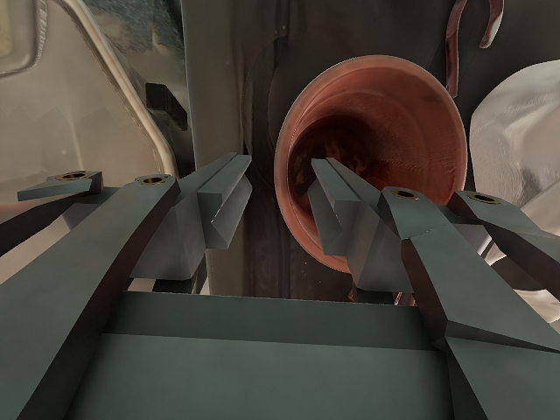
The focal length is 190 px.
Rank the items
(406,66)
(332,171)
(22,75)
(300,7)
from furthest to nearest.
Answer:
(22,75)
(300,7)
(406,66)
(332,171)

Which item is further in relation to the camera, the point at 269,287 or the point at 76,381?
the point at 269,287

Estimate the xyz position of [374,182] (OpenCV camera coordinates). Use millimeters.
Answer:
(92, -27, 182)

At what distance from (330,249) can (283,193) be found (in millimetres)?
48

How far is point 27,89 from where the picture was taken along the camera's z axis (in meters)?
0.17

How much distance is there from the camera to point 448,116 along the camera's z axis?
0.12 m

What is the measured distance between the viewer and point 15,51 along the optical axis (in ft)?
0.54

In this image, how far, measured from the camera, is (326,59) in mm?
163

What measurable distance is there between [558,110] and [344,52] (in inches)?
5.78

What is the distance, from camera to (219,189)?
58mm

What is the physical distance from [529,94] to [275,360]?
0.797ft

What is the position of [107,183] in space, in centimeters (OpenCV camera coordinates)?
(-18.3, -2.8, 19.9)

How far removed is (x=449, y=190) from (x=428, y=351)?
154mm

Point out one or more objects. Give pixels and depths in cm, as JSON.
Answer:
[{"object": "reddish-brown plant pot hanger", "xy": [459, 3], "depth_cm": 15.9}]

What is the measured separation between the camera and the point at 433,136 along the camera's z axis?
0.13 metres

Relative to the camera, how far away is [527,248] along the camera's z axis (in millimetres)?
30

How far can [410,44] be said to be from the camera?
169mm

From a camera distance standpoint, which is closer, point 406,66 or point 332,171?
point 332,171
